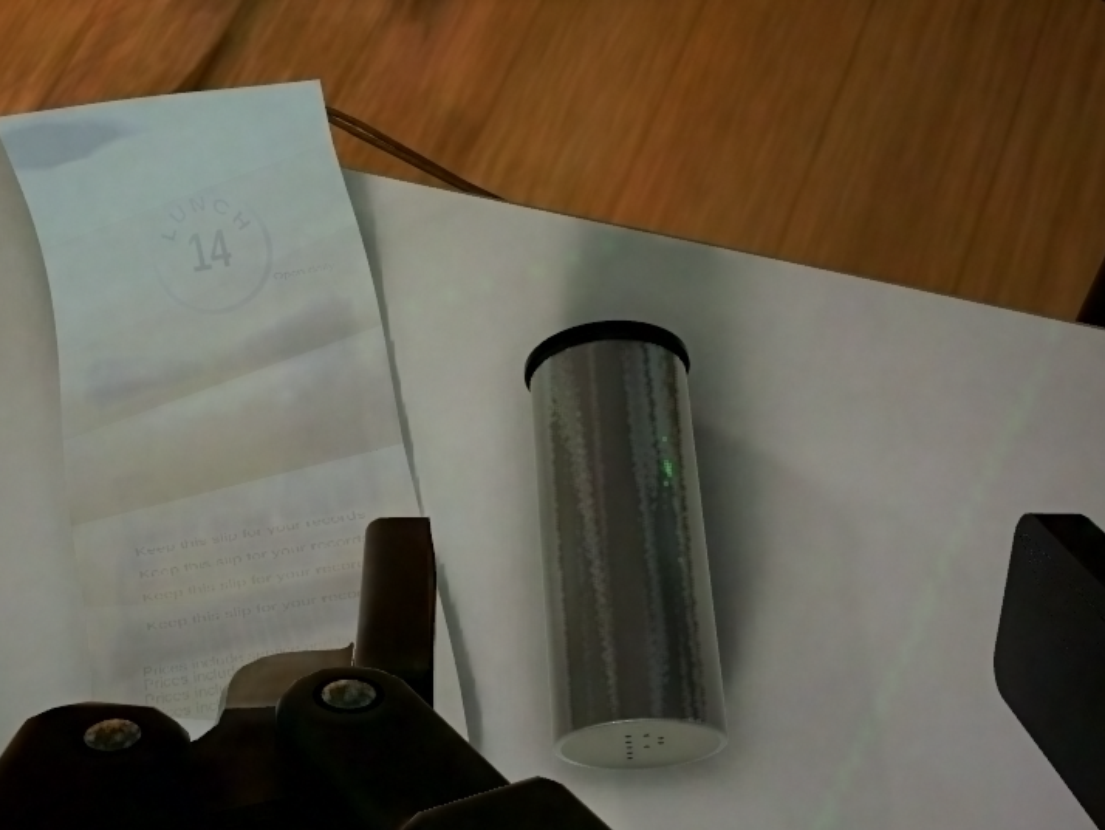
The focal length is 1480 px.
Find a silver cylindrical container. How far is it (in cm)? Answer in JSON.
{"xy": [593, 476], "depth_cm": 28.0}
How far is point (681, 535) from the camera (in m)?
0.276
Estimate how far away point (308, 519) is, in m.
0.322
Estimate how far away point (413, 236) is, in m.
0.353
